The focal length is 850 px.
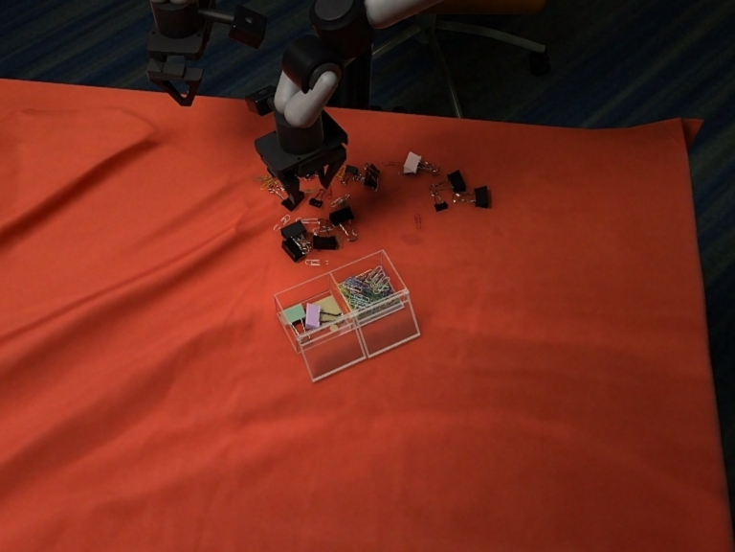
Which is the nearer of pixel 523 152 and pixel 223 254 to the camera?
pixel 223 254

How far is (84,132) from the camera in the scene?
4.162 feet

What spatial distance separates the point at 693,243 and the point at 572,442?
0.36 m

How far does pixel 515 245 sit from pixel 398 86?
124.3cm

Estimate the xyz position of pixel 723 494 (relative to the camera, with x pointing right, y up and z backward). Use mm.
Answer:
(429, -263, -1020)

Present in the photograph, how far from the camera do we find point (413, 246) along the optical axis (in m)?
1.19

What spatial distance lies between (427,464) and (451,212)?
1.234ft

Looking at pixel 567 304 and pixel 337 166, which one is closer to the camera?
pixel 337 166

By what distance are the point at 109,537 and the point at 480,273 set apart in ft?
1.90

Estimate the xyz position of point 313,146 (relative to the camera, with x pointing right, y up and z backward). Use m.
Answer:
(-0.066, 0.157, -1.026)

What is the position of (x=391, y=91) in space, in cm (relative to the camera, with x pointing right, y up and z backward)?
(6.7, 50.6, -232.3)

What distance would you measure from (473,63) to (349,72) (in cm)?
80.0

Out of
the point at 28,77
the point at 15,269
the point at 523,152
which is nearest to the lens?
the point at 15,269

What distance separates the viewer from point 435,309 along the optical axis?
3.729 feet

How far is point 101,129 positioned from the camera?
126.9 cm

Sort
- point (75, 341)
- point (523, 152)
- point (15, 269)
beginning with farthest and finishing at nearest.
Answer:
point (523, 152), point (15, 269), point (75, 341)

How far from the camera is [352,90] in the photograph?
5.672 ft

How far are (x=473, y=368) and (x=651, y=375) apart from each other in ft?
0.76

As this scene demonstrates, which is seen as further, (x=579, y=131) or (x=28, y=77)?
(x=28, y=77)

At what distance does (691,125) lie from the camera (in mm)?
1340

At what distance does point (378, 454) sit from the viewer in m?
1.03

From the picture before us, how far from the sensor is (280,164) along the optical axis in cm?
102.2

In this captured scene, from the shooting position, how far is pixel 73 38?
2.39 meters
